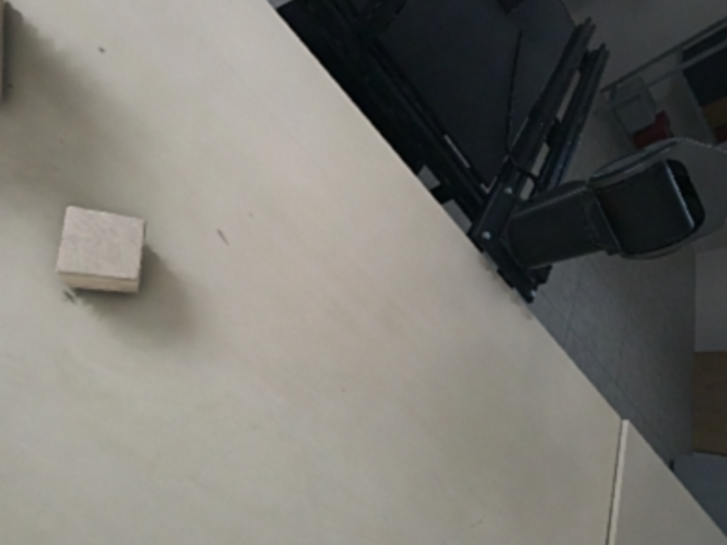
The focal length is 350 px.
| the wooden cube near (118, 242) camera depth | 19 centimeters. |
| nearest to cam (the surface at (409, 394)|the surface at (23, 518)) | The surface at (23, 518). |
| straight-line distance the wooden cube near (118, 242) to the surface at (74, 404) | 10 centimeters. |
